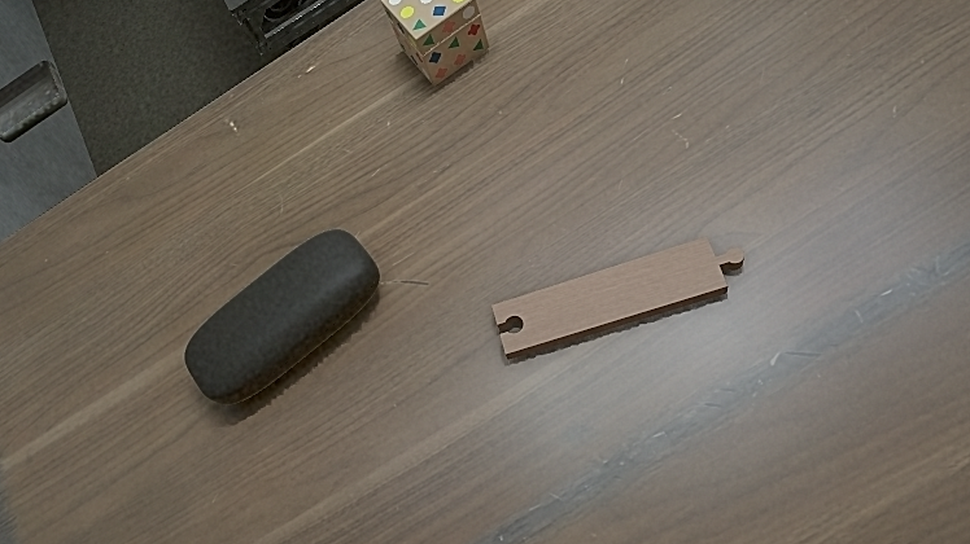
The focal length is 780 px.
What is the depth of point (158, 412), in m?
0.61
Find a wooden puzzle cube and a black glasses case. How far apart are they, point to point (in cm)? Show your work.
Wooden puzzle cube: at (450, 21), depth: about 59.4 cm
Black glasses case: at (296, 305), depth: about 55.3 cm
Difference in the image plane: about 24.7 cm
Depth difference = 59.4 - 55.3 = 4.1 cm
Straight-line distance = sqrt(difference in the image plane^2 + depth difference^2) = sqrt(24.7^2 + 4.1^2) = 25.0 cm
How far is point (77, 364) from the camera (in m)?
0.65
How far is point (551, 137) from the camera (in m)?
0.59
